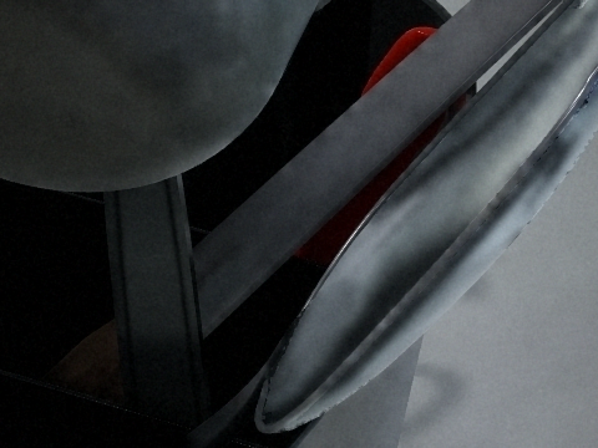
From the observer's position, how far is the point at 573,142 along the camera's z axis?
35.9 centimetres

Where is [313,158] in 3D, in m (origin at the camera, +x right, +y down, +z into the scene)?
(0.003, -0.012, 0.490)

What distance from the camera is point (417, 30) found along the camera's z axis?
49.0cm

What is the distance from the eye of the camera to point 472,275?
37.3 centimetres

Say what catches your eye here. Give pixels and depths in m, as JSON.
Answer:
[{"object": "metal utensil", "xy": [390, 103], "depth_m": 0.484}, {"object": "metal serving spoon", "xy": [485, 147], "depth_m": 0.425}]

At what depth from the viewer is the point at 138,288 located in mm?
421

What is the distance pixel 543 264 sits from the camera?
0.709 meters

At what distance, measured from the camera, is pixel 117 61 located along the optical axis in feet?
0.975

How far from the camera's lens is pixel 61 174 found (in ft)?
1.042

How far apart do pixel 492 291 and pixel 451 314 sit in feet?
0.053

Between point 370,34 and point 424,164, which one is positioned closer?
point 424,164

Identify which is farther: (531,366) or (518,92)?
(531,366)

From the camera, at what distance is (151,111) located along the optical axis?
303mm

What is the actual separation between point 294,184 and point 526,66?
0.079 m

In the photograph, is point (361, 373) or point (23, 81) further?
point (361, 373)

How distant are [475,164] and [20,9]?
0.471 feet

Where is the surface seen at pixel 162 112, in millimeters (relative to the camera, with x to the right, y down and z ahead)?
(-15, -13, 304)
